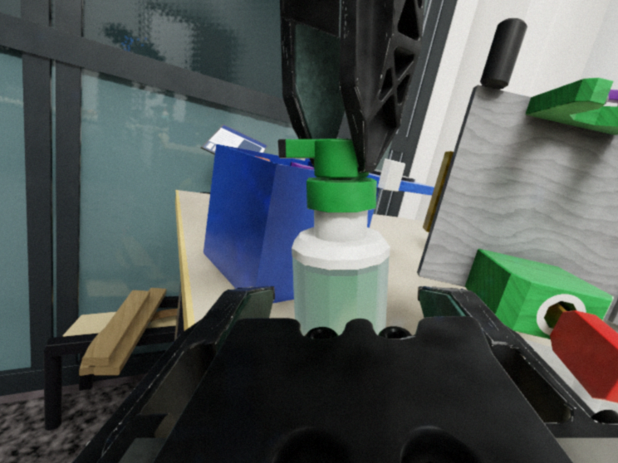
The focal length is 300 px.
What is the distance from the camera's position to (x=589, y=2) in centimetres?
113.2

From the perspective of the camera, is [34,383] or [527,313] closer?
[527,313]

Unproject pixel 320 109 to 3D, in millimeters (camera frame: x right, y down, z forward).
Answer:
(5, -49, 122)

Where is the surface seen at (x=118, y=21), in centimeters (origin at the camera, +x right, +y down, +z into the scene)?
(-49.5, -55.5, 86.3)

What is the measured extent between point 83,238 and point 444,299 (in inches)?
45.38

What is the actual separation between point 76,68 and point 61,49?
0.045 metres

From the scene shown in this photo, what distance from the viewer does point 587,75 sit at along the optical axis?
48.72 inches

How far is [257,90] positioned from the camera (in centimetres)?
104.5

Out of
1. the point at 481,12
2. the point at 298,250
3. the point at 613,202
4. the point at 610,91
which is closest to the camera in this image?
the point at 298,250

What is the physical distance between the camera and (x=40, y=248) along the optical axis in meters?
0.951

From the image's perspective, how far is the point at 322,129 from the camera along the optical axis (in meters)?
0.124

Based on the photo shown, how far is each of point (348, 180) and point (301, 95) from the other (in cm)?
3.6

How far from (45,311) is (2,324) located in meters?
0.106

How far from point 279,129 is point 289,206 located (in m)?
0.941

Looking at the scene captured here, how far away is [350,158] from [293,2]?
0.062 meters

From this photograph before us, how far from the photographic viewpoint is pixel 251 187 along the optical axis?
25.7 centimetres

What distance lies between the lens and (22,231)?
0.935m

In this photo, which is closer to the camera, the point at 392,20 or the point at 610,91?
the point at 392,20

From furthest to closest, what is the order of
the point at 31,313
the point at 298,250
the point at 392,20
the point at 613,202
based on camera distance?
the point at 31,313
the point at 613,202
the point at 298,250
the point at 392,20

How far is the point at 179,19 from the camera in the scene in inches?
35.75

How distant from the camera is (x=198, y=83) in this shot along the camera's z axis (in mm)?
956

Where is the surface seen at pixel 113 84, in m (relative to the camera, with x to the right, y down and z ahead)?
(-0.530, -0.407, 0.902)

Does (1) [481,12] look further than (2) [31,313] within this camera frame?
Yes
